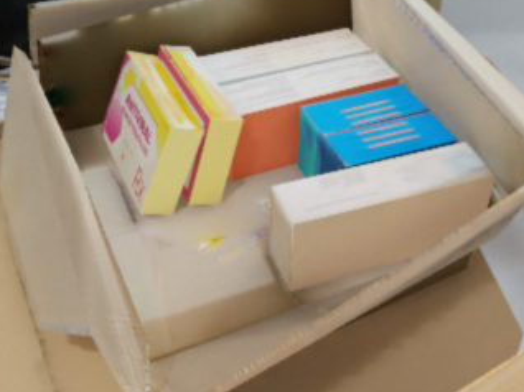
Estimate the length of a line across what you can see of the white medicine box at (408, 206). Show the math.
Physical size ≈ 15.0 cm
Edges: (270, 241), (492, 185)
Apparent size = √((492 − 270)² + (241 − 185)²) = 229 px
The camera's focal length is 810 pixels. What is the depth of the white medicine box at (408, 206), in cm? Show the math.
Distance from the camera = focal length × physical size ÷ apparent size = 810 × 15.0 ÷ 229 = 53.1 cm
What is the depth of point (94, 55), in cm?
58.5
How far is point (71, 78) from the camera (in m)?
0.593
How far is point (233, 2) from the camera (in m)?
0.615
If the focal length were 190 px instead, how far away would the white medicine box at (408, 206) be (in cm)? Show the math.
Distance from the camera = focal length × physical size ÷ apparent size = 190 × 15.0 ÷ 229 = 12.4 cm
